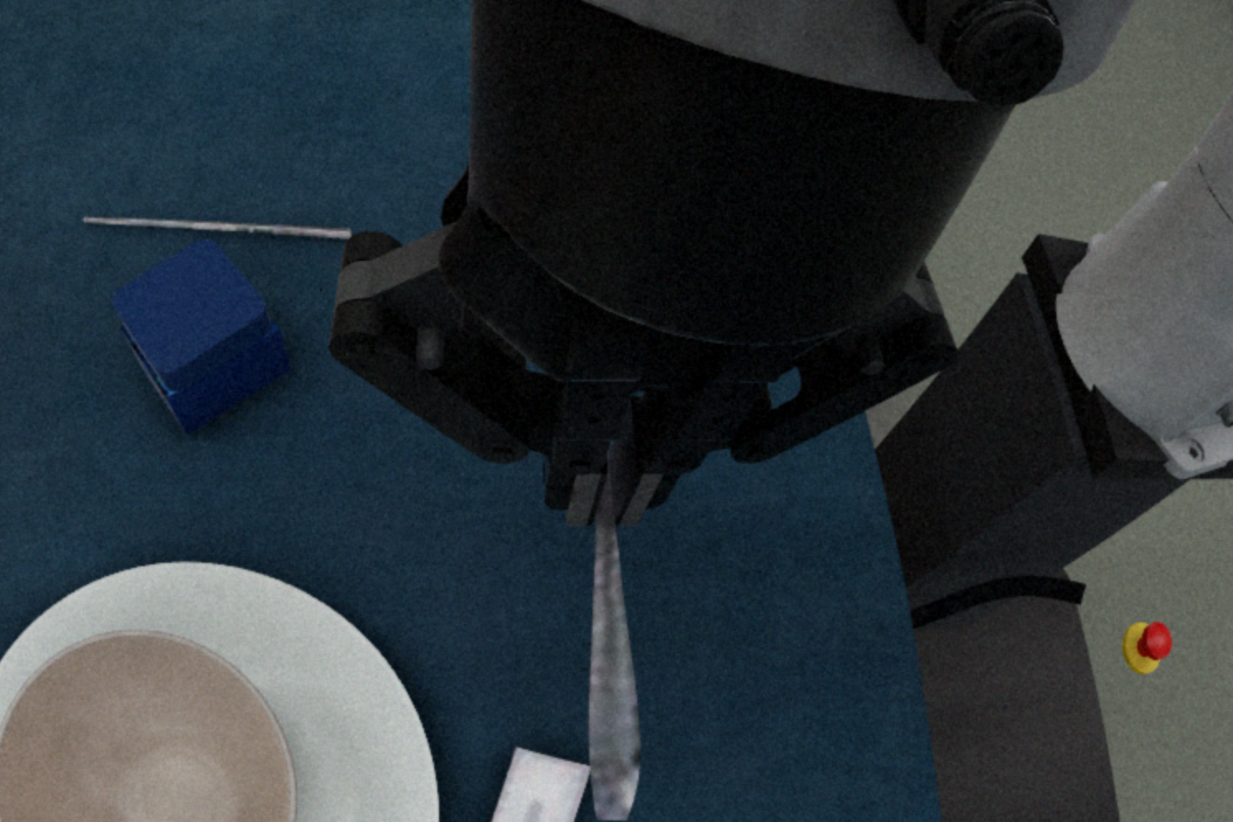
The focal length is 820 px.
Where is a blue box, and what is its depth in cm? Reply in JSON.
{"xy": [200, 340], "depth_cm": 35.5}
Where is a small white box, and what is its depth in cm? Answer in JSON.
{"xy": [548, 809], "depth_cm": 28.3}
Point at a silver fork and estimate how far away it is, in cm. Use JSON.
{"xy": [611, 621], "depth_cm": 20.3}
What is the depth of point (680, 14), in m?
0.061
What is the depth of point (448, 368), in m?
0.160
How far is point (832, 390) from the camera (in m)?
0.164
